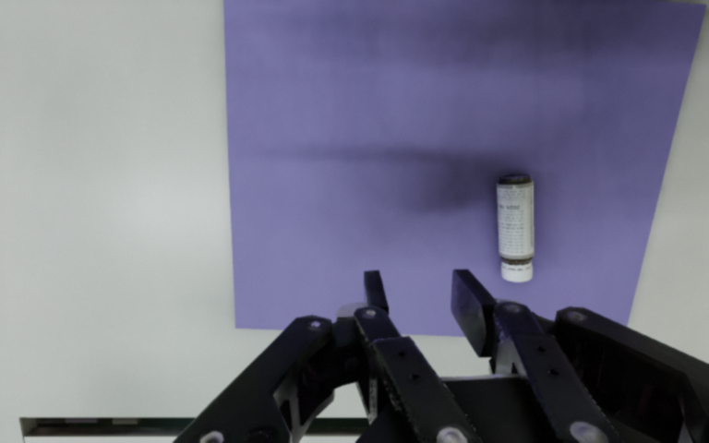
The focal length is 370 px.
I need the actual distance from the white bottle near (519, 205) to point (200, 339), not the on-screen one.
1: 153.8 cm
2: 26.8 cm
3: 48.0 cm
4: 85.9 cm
2
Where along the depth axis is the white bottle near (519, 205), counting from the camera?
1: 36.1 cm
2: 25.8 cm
2
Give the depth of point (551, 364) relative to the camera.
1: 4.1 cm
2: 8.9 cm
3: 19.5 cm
2
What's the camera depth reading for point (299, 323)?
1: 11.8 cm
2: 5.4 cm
1
